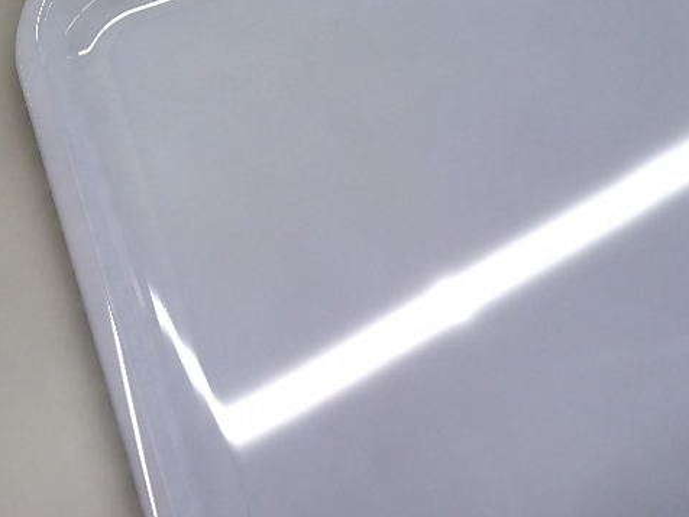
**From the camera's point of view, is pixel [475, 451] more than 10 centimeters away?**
yes

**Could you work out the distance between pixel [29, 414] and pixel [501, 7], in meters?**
0.160 meters

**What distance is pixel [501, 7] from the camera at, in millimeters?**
302 millimeters

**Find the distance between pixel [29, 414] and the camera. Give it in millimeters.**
286 millimeters

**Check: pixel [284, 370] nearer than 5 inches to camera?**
no

